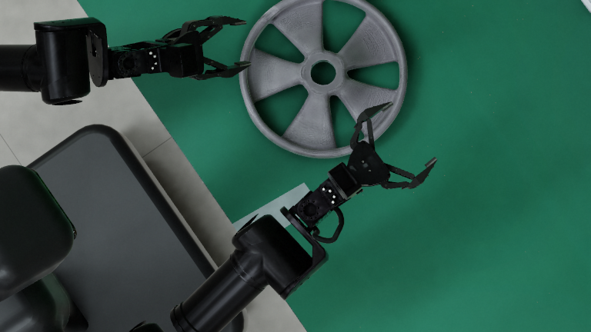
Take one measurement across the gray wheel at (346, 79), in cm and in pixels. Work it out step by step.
Physical size ≈ 29.1 cm
Edge pixels: (239, 79), (407, 79)
Apparent size = 407 - 239 = 168 px
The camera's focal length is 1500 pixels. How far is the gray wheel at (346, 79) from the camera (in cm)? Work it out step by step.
Distance = focal length · physical size / apparent size = 1500 · 29.1 / 168 = 259.8 cm
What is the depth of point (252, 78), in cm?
262.9
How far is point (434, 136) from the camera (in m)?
2.620
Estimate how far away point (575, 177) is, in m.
2.605
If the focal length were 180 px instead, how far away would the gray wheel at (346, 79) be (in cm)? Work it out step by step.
Distance = focal length · physical size / apparent size = 180 · 29.1 / 168 = 31.2 cm
